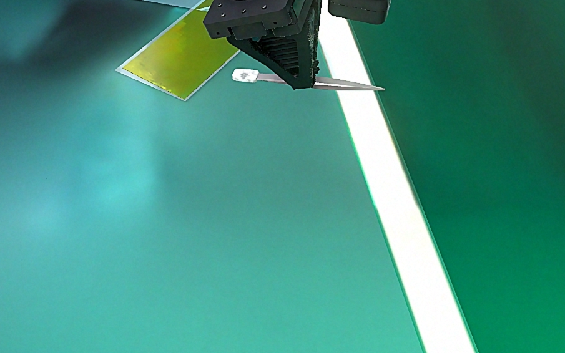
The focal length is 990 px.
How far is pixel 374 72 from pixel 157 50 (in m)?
0.204

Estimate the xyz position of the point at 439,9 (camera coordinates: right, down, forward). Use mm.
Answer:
(155, -166, 979)

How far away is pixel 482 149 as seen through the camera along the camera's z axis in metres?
0.841

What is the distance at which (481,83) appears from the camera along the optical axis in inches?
35.46

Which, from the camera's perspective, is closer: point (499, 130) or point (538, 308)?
point (538, 308)

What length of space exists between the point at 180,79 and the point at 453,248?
0.977ft

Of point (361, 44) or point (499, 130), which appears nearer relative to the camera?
point (499, 130)

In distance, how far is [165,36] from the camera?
94.0cm

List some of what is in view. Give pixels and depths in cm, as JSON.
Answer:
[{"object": "tweezers", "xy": [333, 85], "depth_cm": 77.1}]

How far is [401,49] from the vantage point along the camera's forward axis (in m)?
0.935

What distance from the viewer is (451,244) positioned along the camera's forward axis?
767mm

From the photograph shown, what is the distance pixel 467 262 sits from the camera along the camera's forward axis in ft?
2.476

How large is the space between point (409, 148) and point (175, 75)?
22.5 cm

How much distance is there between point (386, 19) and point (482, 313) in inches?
14.03

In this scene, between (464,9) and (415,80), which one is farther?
(464,9)

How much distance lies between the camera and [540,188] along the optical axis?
0.809m

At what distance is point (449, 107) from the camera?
0.878 m

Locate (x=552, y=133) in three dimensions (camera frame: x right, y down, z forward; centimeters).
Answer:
(23.4, -3.8, 85.5)
